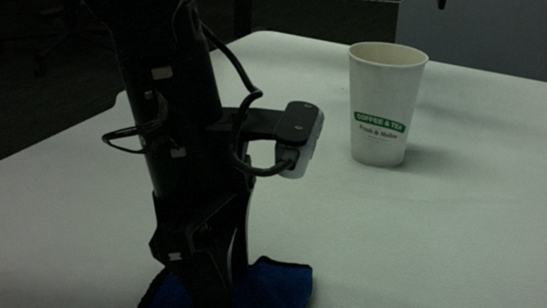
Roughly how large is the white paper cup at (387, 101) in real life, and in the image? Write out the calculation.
Physical size ≈ 13.6 cm
Edges: (387, 43), (387, 166)
Apparent size = 166 - 43 = 123 px
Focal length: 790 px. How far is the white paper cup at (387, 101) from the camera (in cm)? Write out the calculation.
Depth = focal length * physical size / apparent size = 790 * 13.6 / 123 = 87.3 cm
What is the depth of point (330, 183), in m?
0.794
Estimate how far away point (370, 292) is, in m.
0.619
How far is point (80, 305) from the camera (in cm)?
56.6
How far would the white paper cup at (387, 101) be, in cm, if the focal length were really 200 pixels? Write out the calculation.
Depth = focal length * physical size / apparent size = 200 * 13.6 / 123 = 22.1 cm
